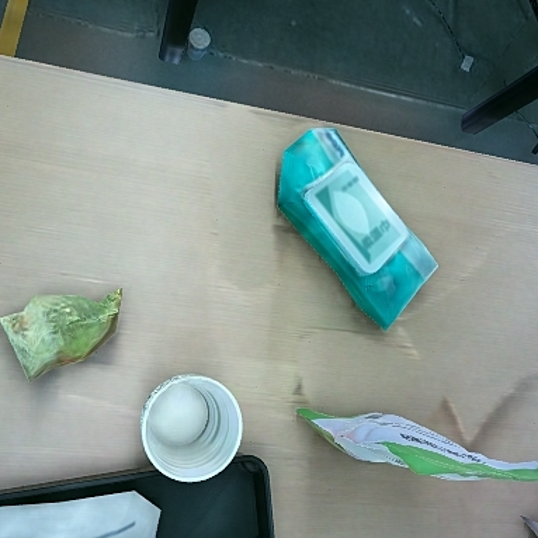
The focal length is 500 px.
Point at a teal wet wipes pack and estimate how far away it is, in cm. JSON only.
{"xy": [319, 179], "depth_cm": 48.0}
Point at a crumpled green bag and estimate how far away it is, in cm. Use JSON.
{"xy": [31, 335], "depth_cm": 40.2}
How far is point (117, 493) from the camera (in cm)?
41.4
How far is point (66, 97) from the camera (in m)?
0.485
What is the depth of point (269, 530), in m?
0.426
